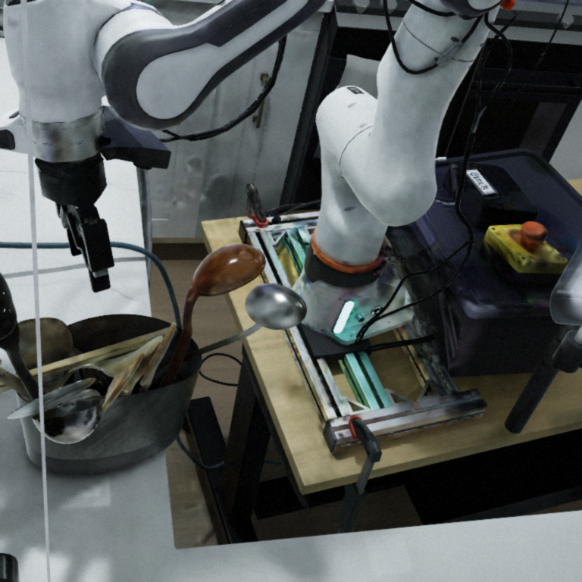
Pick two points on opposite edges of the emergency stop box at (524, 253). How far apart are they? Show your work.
Physical span ≈ 10.1 cm
Opposite edges: (502, 276), (547, 231)
Span in pixels = sqrt((547 - 502)^2 + (276 - 231)^2) = 64 px
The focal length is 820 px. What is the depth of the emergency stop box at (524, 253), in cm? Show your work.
Depth = focal length * physical span / span in pixels = 820 * 10.1 / 64 = 129.4 cm
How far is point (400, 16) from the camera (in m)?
2.009
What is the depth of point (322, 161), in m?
1.251
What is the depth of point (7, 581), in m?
0.600
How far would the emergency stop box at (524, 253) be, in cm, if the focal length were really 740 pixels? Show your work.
Depth = focal length * physical span / span in pixels = 740 * 10.1 / 64 = 116.8 cm
